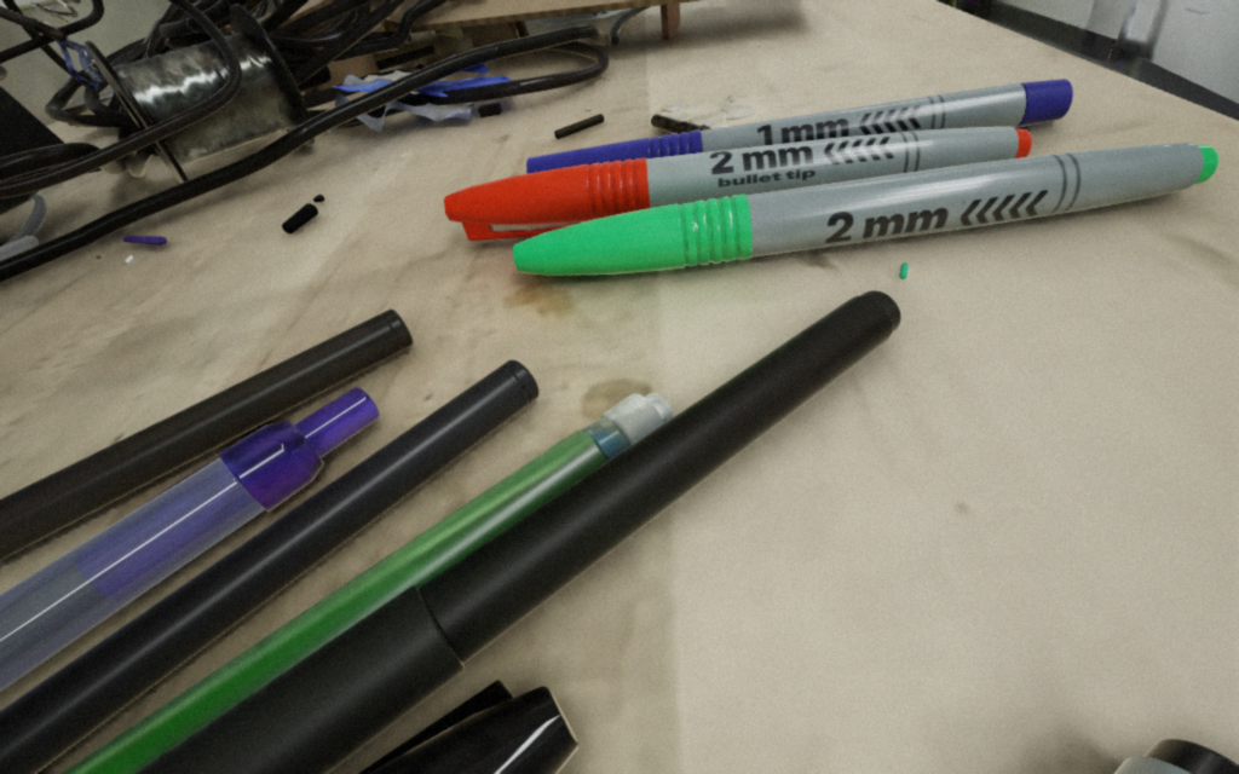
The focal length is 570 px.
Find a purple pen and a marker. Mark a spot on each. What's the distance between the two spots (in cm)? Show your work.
Purple pen: pixel (104, 579), depth ≈ 7.4 cm
Marker: pixel (1073, 180), depth ≈ 10.7 cm
Difference across the image ≈ 16.5 cm
Depth difference = 10.7 − 7.4 = 3.3 cm
Total distance = √(difference across the image² + depth difference²) = √(16.5² + 3.3²) = 16.8 cm
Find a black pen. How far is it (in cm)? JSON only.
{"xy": [17, 521], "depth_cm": 8.8}
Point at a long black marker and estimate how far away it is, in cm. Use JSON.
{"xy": [606, 495], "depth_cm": 6.7}
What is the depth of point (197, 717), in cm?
5.8
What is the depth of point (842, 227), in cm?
11.3
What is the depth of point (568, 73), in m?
0.246
